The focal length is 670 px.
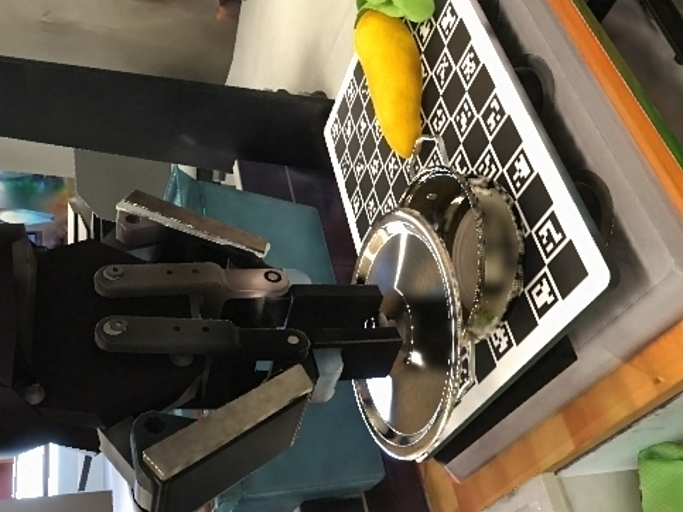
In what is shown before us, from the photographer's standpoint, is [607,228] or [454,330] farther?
[607,228]

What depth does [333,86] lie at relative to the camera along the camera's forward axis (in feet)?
7.022

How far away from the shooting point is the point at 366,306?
0.265 m

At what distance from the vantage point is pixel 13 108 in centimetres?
52.1

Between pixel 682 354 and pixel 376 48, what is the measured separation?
0.809ft

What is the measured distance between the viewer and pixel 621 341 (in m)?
0.312

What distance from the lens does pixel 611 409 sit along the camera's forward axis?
1.059 ft

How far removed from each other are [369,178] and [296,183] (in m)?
0.143

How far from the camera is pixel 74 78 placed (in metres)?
0.512

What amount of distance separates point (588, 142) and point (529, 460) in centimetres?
17.9

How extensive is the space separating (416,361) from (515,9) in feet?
0.792

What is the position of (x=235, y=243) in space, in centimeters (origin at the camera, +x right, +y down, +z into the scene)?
(-4.1, -0.4, 26.0)

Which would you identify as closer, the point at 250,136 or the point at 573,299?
the point at 573,299

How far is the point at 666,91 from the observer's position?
16.64 inches

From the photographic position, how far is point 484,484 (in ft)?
1.345

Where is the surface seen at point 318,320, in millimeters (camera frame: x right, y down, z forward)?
(-9, 25, 263)

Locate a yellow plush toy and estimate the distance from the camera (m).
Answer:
(374, 38), 0.417 m

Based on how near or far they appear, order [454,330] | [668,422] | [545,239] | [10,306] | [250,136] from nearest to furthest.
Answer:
[10,306], [454,330], [545,239], [668,422], [250,136]
